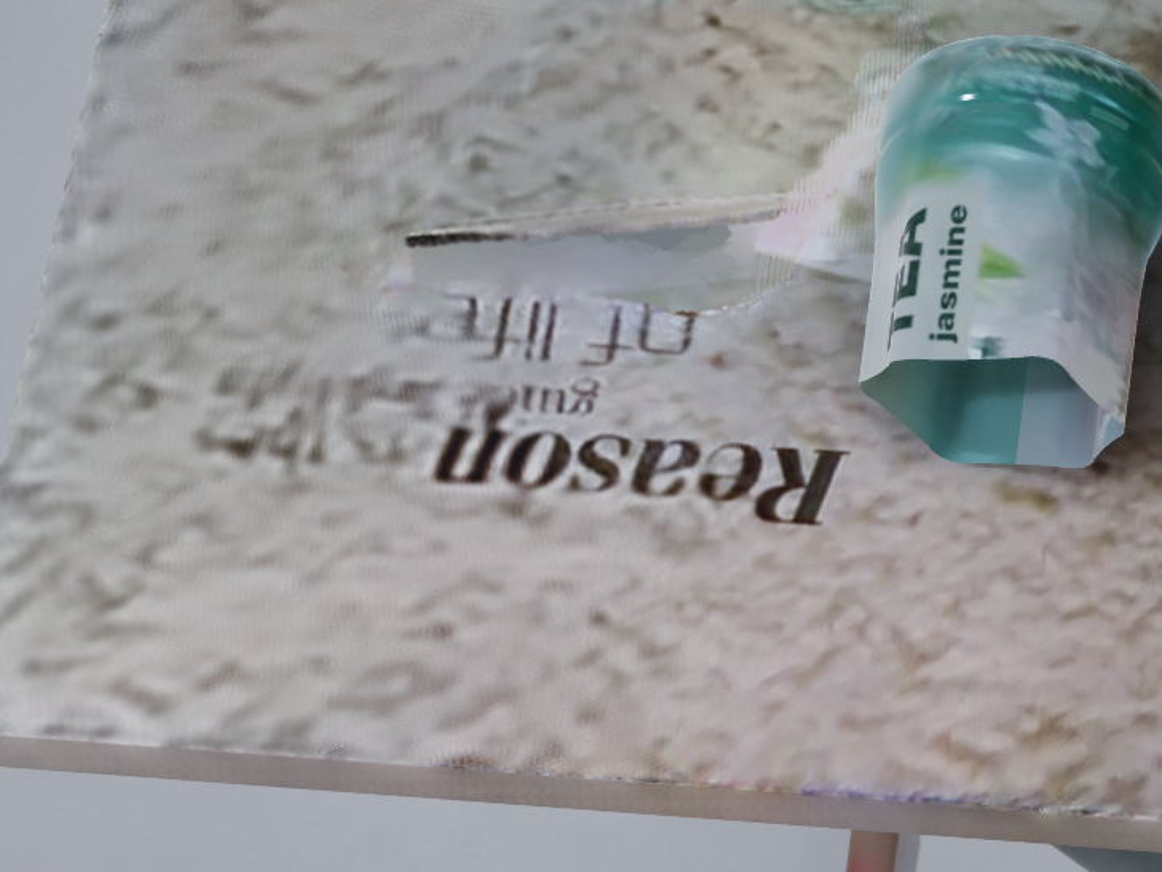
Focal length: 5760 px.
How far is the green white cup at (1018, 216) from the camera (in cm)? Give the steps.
True span: about 9.6 cm
Endpoints: (991, 463), (1039, 36)
Apparent span = sqrt((1039 - 991)^2 + (463 - 36)^2) = 430 px
Depth = focal length * true span / apparent span = 5760 * 9.6 / 430 = 128.6 cm
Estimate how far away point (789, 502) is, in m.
1.281
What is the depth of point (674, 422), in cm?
129.4
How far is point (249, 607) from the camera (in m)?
1.280
